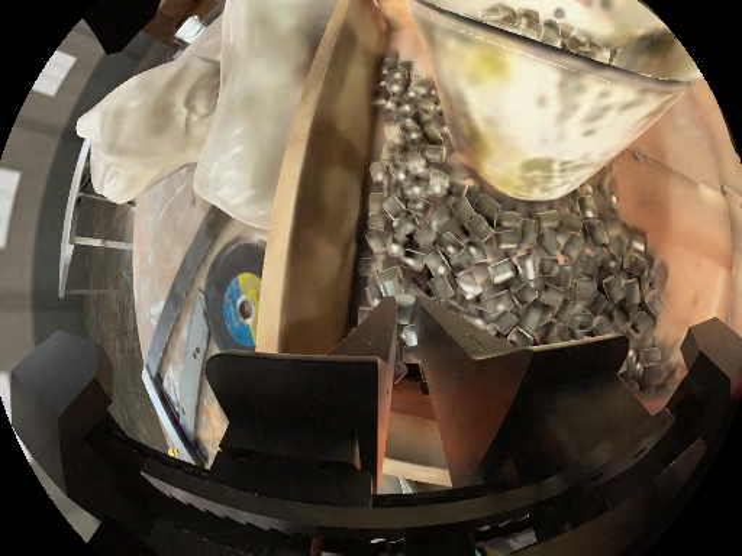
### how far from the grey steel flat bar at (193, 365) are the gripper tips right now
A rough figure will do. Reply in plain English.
Something like 24 cm.

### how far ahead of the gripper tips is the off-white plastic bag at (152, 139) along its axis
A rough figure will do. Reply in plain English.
The off-white plastic bag at (152, 139) is 8 cm ahead.

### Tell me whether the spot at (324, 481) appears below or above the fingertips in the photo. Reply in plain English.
The spot at (324, 481) appears below the fingertips in the photo.

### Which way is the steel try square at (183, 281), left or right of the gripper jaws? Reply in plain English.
Left, no doubt.

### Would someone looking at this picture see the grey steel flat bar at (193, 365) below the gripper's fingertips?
Yes.

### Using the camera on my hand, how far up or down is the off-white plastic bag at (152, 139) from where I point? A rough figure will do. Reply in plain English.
Just 10 cm up.

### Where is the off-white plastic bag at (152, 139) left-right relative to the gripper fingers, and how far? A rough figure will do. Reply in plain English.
19 cm to the left, approximately.

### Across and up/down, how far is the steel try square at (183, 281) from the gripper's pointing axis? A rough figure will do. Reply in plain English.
To line the gripper up with the steel try square at (183, 281) in its own frame, it should move 21 cm to the left and 4 cm down.

